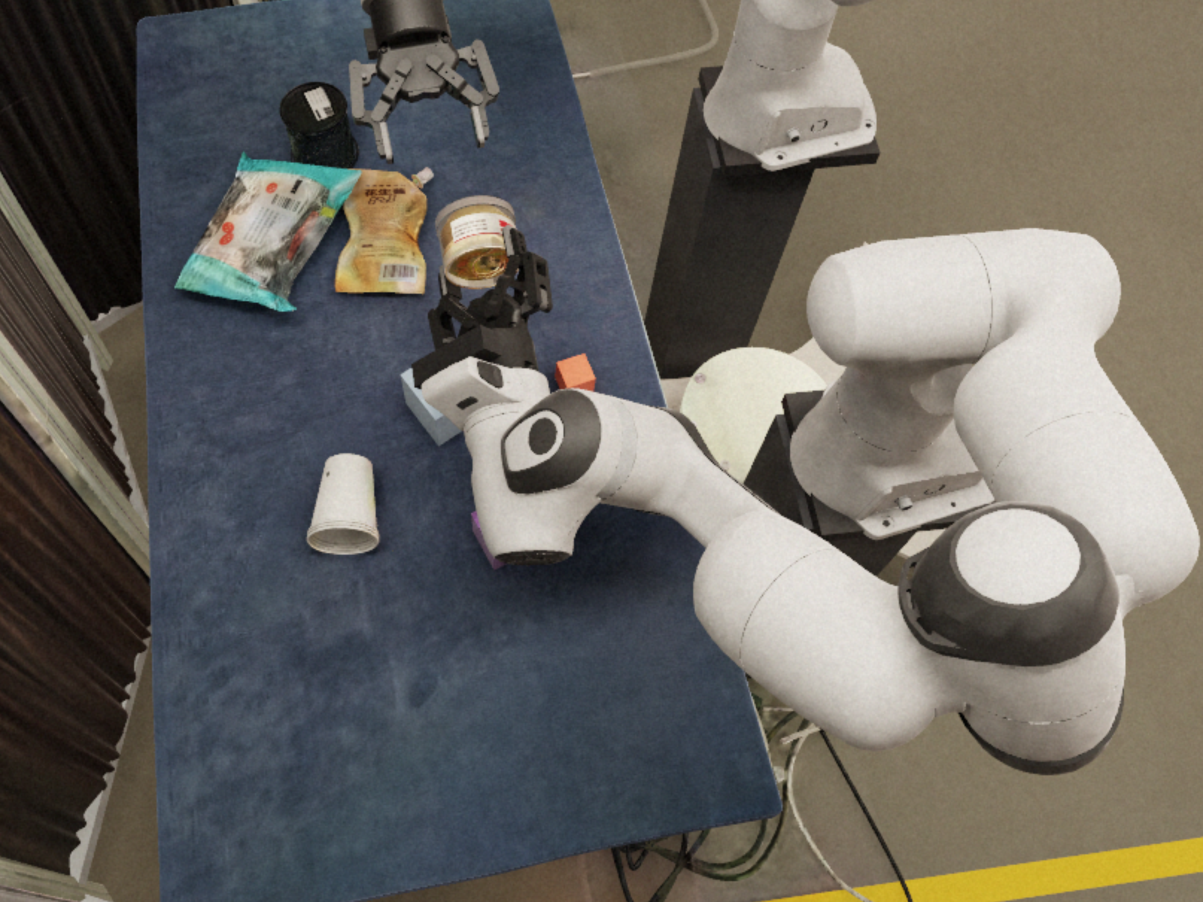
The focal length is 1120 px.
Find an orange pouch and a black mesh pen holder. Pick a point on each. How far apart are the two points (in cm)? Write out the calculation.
Orange pouch: pixel (388, 210), depth ≈ 140.7 cm
Black mesh pen holder: pixel (298, 114), depth ≈ 139.0 cm
Offset in the image plane ≈ 16.1 cm
Depth offset = 140.7 − 139.0 = 1.7 cm
Straight-line distance = √(offset in the image plane² + depth offset²) = √(16.1² + 1.7²) = 16.2 cm
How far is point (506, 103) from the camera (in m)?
1.516
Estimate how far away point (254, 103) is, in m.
1.517
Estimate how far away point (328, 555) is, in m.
1.201
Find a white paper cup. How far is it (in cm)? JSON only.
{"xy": [342, 477], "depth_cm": 118.5}
